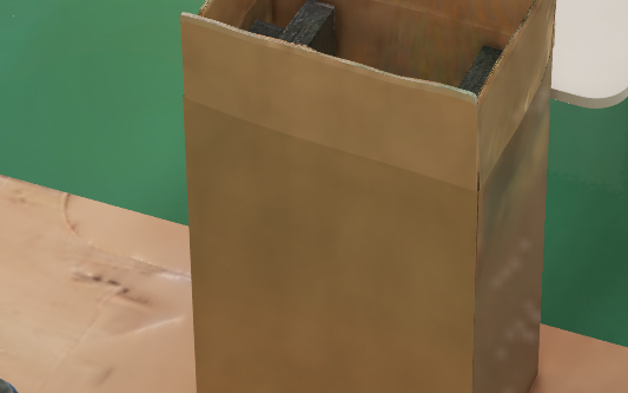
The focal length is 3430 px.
[request] Work out how far pixel (451, 143) is from the camera's viewpoint. [cm]
[reply] Maybe 407 centimeters.
[request] Work out how far the large cardboard box located at (348, 205) is from the camera's viewpoint. [cm]
[reply] Maybe 421 centimeters.
[request] Work out how far pixel (152, 176) is from the camera's viewpoint. [cm]
[reply] Maybe 519 centimeters.
[request] Work out how far pixel (158, 272) is from the camera's viewpoint. [cm]
[reply] Maybe 483 centimeters.
[request] Work out how far pixel (58, 44) is from the camera's viewpoint. [cm]
[reply] Maybe 543 centimeters.
[request] Work out how far pixel (277, 80) is from the camera's viewpoint. [cm]
[reply] Maybe 413 centimeters.
